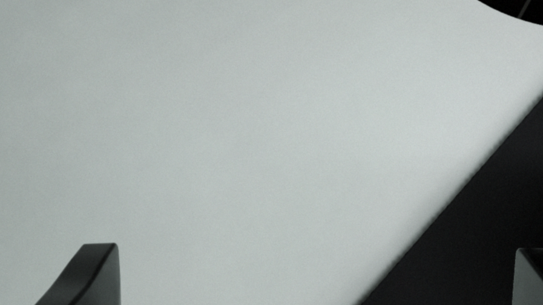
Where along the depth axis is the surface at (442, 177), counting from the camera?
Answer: approximately 0.363 m
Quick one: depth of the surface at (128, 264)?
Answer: approximately 0.351 m
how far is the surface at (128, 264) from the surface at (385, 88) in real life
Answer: approximately 0.160 m
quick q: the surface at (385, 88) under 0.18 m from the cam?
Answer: no
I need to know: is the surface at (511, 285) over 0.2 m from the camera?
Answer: yes
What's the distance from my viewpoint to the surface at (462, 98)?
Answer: approximately 0.379 m
